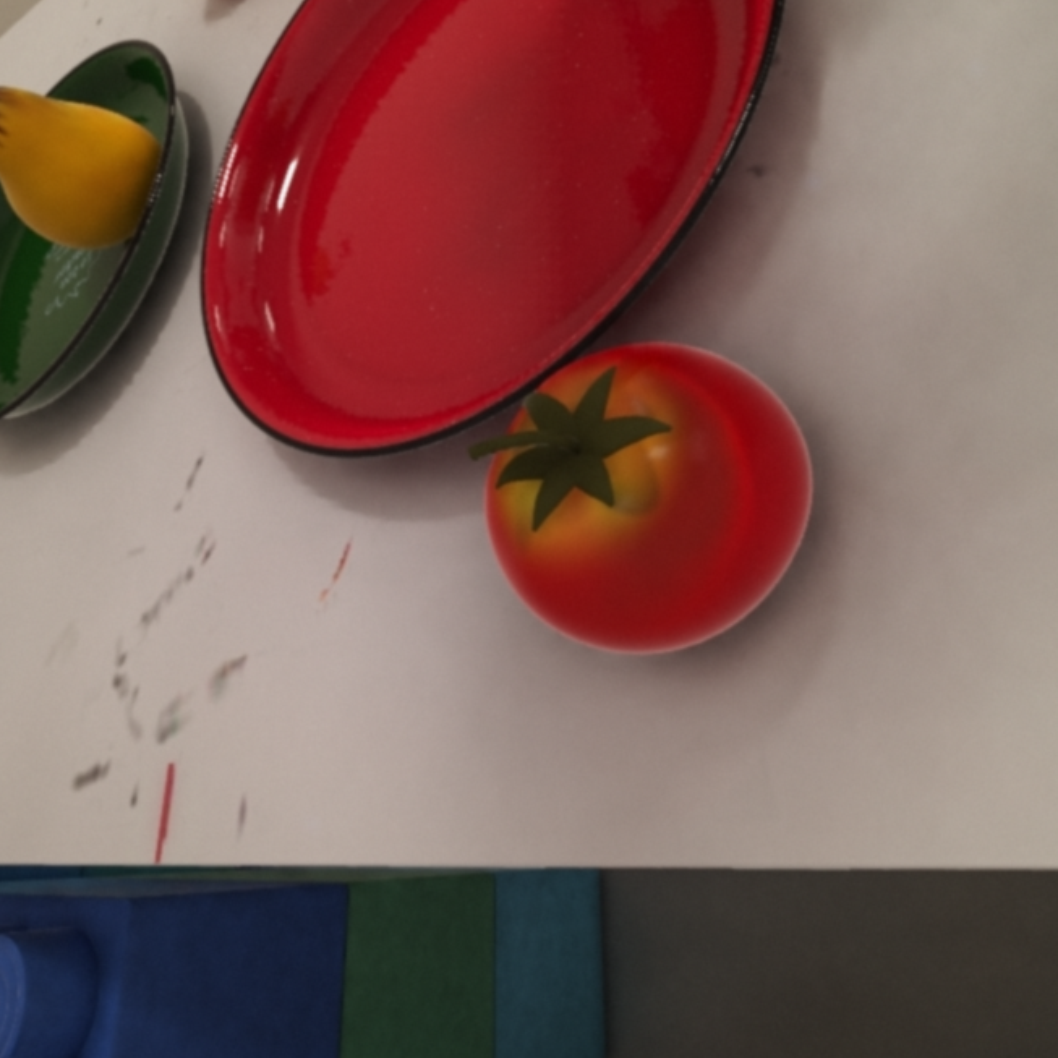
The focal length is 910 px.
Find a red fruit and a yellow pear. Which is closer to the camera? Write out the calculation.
Red fruit: pixel (600, 473), depth ≈ 18.7 cm
Yellow pear: pixel (67, 183), depth ≈ 41.0 cm
Compare the depths: 18.7 < 41.0
Closer to the camera: red fruit
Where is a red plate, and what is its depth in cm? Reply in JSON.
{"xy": [417, 188], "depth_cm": 33.6}
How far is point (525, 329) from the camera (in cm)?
28.7
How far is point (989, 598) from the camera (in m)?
0.191
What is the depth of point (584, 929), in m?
0.802
